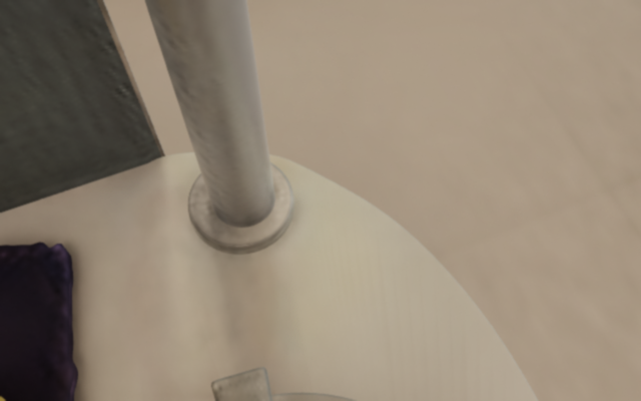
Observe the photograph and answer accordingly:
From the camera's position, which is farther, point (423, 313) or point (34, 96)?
point (423, 313)

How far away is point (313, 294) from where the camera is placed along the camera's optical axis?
254 mm

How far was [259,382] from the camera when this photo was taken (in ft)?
0.71

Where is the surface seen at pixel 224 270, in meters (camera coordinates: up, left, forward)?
(-0.026, 0.036, 0.259)

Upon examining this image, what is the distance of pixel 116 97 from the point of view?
24.5 cm

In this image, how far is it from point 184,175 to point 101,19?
0.266ft

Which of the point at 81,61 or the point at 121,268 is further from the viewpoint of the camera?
the point at 121,268

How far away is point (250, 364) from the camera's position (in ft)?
0.79

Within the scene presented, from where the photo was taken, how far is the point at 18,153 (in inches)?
9.82

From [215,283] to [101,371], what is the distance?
5.0 cm

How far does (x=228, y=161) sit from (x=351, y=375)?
0.09 m

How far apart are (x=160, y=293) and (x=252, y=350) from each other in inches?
1.63

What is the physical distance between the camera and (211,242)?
0.26 metres

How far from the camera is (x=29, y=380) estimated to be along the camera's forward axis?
0.23 metres

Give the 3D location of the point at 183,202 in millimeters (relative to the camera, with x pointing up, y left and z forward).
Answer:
(-1, 54, 272)

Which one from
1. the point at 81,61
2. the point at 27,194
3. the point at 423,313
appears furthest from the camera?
the point at 27,194

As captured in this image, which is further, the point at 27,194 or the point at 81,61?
the point at 27,194

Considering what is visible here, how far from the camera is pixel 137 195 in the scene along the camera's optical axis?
0.27 meters

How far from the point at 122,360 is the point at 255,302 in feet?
0.17

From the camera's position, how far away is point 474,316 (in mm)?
250

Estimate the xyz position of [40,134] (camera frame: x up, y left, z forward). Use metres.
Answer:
(0.024, 0.101, 0.245)

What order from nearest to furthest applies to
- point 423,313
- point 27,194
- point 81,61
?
point 81,61 < point 423,313 < point 27,194

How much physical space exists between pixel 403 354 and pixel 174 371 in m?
0.08
